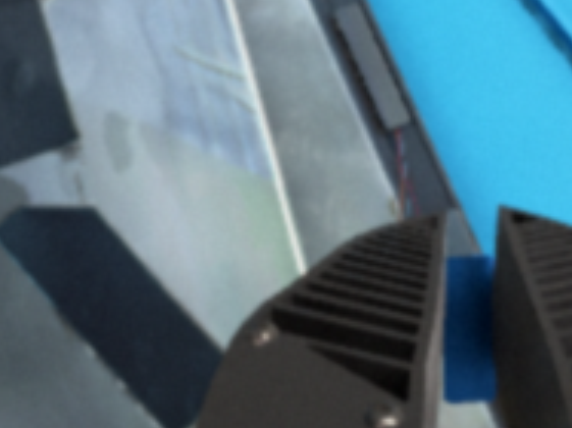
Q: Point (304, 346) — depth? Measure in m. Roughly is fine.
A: Somewhere near 0.09 m.
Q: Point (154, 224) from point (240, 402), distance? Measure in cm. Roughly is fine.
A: Around 11 cm.
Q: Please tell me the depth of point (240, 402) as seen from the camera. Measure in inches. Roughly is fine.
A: Point (240, 402) sits about 3 in away.
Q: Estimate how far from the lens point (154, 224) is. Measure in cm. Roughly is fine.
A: I'd say 19 cm.
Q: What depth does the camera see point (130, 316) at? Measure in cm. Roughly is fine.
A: Close to 18 cm.
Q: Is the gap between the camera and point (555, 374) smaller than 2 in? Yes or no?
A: No.
